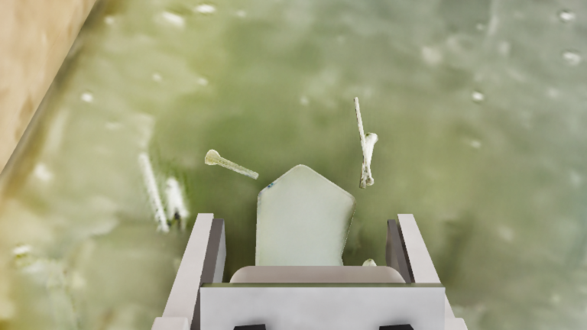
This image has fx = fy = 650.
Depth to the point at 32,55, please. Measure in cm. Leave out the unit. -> 18.3
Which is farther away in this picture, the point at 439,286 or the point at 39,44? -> point at 39,44
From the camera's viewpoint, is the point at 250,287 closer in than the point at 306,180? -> Yes.
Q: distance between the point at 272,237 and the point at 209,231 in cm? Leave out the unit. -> 1.6
